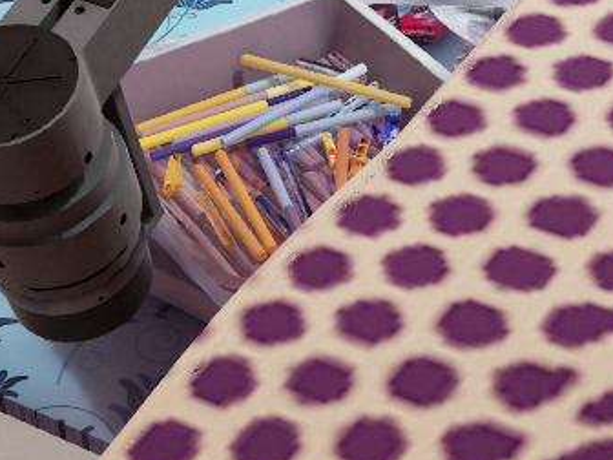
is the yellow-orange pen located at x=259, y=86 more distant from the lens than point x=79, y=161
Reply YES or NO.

YES

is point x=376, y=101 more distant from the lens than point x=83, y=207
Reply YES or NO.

YES

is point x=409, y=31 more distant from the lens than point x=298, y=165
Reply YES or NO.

YES

